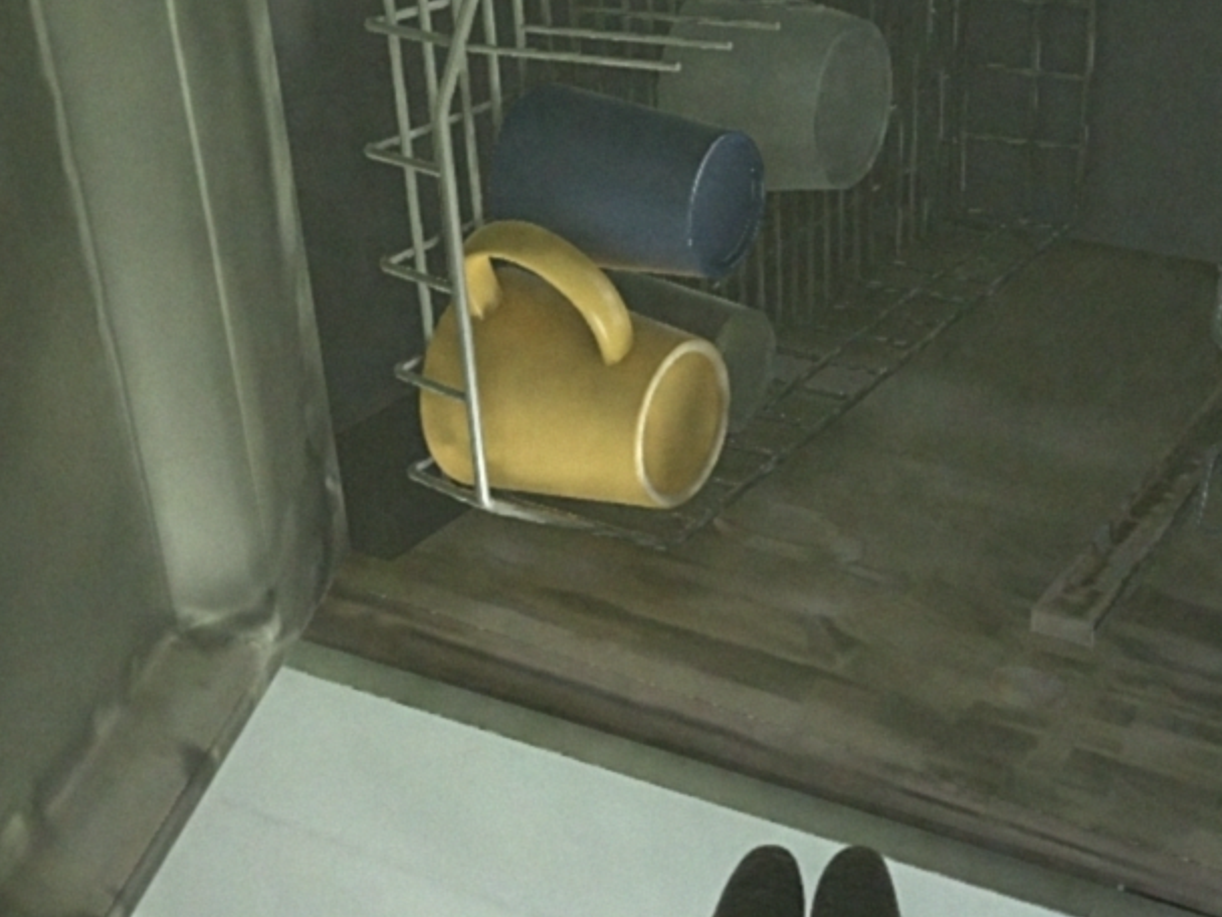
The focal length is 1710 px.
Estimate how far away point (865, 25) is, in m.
0.77
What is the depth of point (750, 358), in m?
0.76
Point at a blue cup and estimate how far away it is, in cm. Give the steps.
Location: (547, 169)
Endpoints: (492, 151), (761, 222)
Apparent size = sqrt((761 - 492)^2 + (222 - 151)^2) = 278 px
True size: about 11.0 cm
Depth = focal length * true size / apparent size = 1710 * 11.0 / 278 = 67.7 cm
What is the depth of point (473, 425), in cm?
64.3
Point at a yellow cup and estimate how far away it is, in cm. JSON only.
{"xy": [654, 439], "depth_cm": 65.8}
